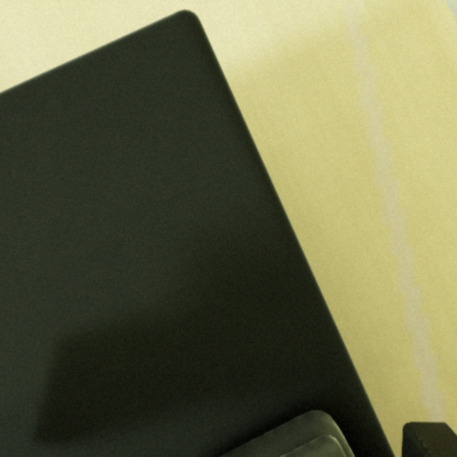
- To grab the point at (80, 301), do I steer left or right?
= left
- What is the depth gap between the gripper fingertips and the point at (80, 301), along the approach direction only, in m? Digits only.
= 0.010
